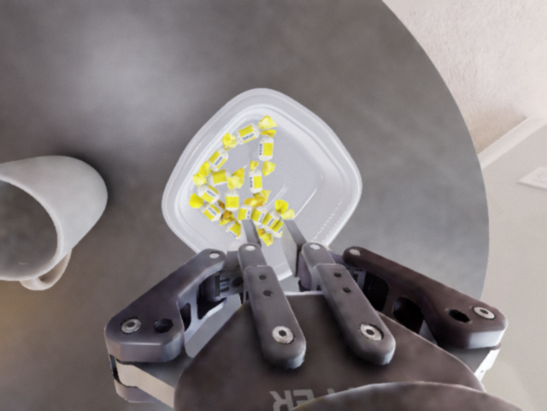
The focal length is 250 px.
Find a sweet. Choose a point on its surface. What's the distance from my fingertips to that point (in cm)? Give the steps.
Where the fingertips would meet: pixel (267, 232), depth ≈ 17.2 cm
Sweet: pixel (262, 155), depth ≈ 27.0 cm
Forward = object depth - fingertip depth = 27.0 - 17.2 = 9.8 cm
Right of the fingertips ≈ 0.4 cm
Down from the fingertips ≈ -7.1 cm
Straight-line distance = sqrt(forward^2 + right^2 + down^2) = sqrt(9.8^2 + 0.4^2 + (-7.1)^2) = 12.1 cm
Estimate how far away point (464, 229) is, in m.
0.336
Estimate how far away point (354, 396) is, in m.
0.039
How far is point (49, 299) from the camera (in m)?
0.334
